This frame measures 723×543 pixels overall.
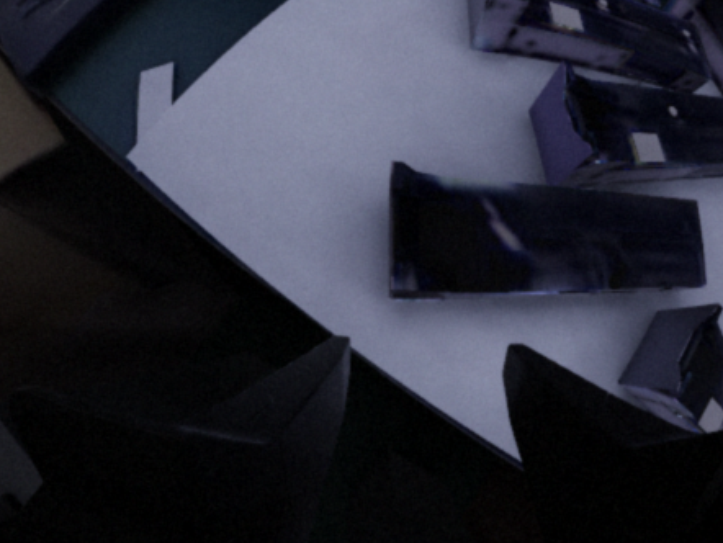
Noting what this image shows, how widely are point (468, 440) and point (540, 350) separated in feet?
2.36

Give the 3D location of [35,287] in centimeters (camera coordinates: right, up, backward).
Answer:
(-28.4, -1.8, -28.7)

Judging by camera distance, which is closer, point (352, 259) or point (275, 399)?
point (275, 399)

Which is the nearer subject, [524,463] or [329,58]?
[524,463]

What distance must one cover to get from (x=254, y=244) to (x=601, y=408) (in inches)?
6.07

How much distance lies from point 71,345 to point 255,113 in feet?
1.26

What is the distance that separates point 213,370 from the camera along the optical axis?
567 mm

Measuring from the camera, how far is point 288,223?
0.604 feet

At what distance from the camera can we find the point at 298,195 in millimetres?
186

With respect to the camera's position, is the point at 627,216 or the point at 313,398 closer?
the point at 313,398

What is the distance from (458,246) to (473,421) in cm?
8.1

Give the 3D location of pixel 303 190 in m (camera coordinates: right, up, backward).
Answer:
(-0.027, 0.036, -0.186)

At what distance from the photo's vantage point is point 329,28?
0.20 metres

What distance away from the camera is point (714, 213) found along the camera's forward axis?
0.18 meters

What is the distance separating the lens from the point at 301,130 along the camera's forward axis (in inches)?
7.46

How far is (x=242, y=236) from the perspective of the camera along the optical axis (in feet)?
0.60

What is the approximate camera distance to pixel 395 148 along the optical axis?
18.8 centimetres

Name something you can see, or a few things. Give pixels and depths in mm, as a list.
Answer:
- dark tray (33, 8): 185 mm
